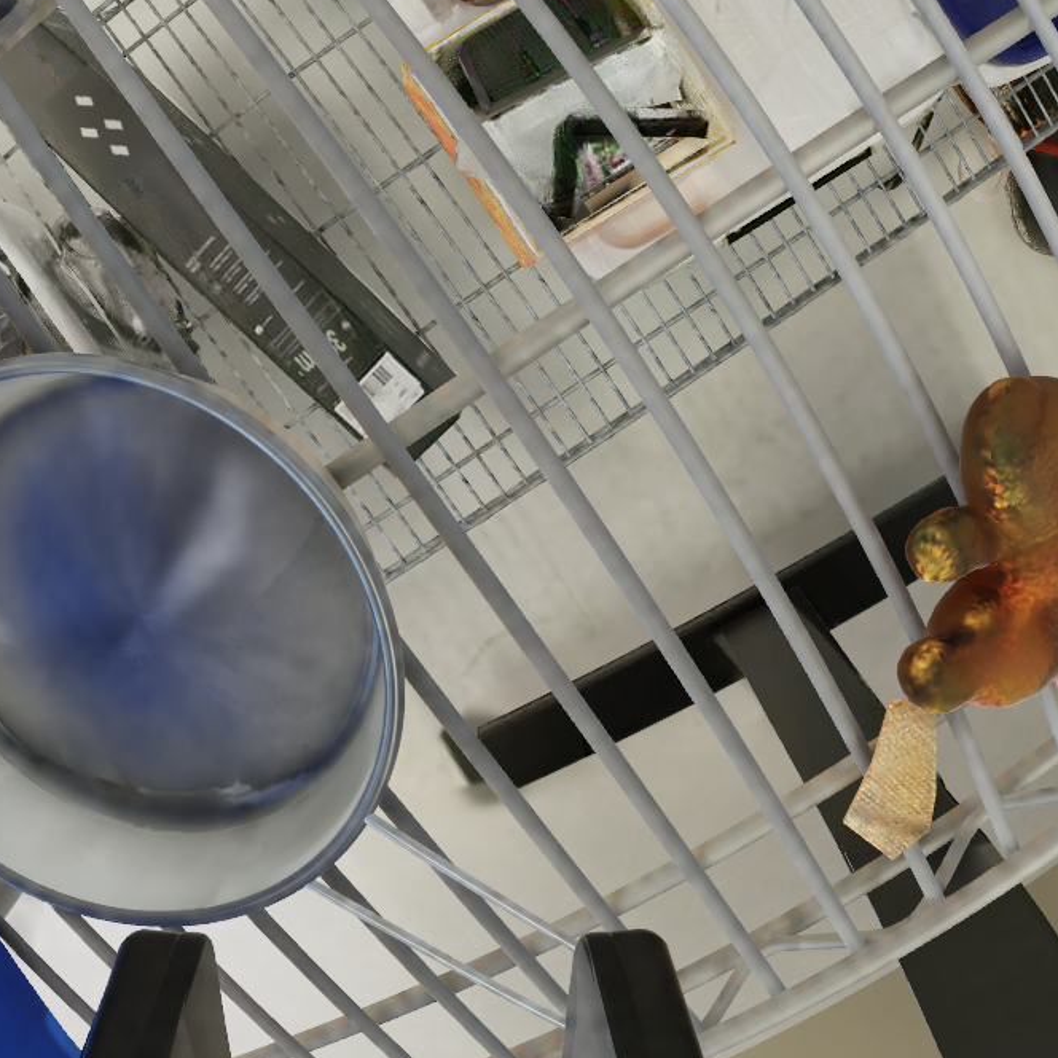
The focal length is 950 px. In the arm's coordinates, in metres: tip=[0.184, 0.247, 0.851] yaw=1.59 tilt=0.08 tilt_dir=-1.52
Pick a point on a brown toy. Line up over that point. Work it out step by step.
Brown toy: pixel (1057, 445)
Where the gripper would land: (470, 327)
Offset right in the picture ≈ 0.094 m
Offset up in the picture ≈ 0.041 m, after correcting for the viewing angle (in raw pixels, the point is below the landing spot)
Picture right, in the arm's axes = (cos(yaw), sin(yaw)) = (cos(1.59), sin(1.59)) = (-0.019, 1.000)
Picture up, in the arm's axes = (-sin(yaw), cos(yaw)) = (-1.000, -0.019)
Move = offset right × picture right + offset up × picture up = 0.094 × (-0.019, 1.000) + 0.041 × (-1.000, -0.019) = (-0.043, 0.093) m
New position = tip + move = (0.184, 0.247) + (-0.043, 0.093) = (0.141, 0.340) m
Distance to move = √((-0.043)² + 0.093²) = 0.102 m
Lined up before moving (within 0.02 m)? 0.102 ≥ 0.02, so no
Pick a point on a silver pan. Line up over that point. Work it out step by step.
Silver pan: pixel (50, 569)
Where the gripper would land: (470, 327)
Offset right in the picture ≈ -0.070 m
Offset up in the picture ≈ 0.010 m, after correcting for the viewing angle (in raw pixels, the point is below the landing spot)
Picture right, in the arm's axes = (cos(yaw), sin(yaw)) = (cos(1.59), sin(1.59)) = (-0.019, 1.000)
Picture up, in the arm's axes = (-sin(yaw), cos(yaw)) = (-1.000, -0.019)
Move = offset right × picture right + offset up × picture up = -0.070 × (-0.019, 1.000) + 0.010 × (-1.000, -0.019) = (-0.009, -0.070) m
New position = tip + move = (0.184, 0.247) + (-0.009, -0.070) = (0.175, 0.177) m
Distance to move = √((-0.009)² + (-0.070)²) = 0.071 m
Lined up before moving (within 0.02 m)? 0.071 ≥ 0.02, so no
